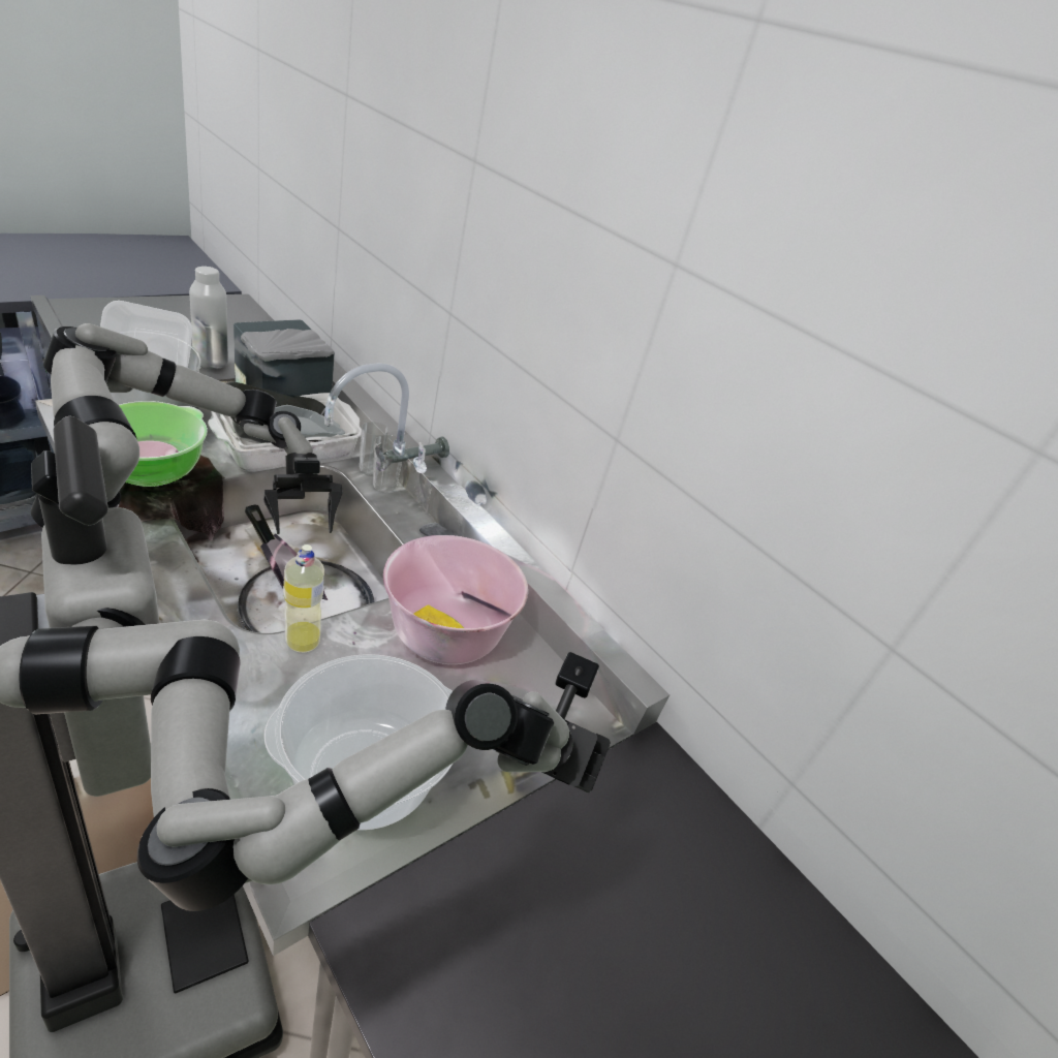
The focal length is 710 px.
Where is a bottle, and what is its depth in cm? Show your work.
Position in the image: (200, 303)
Edges: (206, 266), (212, 368)
Size in the image = √((212 - 206)² + (368 - 266)²) = 102 px
True size ≈ 28.2 cm
Distance from the camera = focal length × true size / size in the image = 710 × 28.2 / 102 = 196.3 cm
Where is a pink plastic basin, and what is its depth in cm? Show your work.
Position in the image: (475, 570)
Edges: (389, 599), (526, 599)
Size in the image = 526 - 389 = 137 px
True size ≈ 26.6 cm
Distance from the camera = focal length × true size / size in the image = 710 × 26.6 / 137 = 137.9 cm
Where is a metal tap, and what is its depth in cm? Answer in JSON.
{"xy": [401, 452], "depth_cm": 166.4}
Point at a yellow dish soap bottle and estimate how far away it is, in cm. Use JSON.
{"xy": [306, 566], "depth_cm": 122.4}
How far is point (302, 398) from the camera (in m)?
1.907
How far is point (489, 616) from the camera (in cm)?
150.2
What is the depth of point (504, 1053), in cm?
88.8
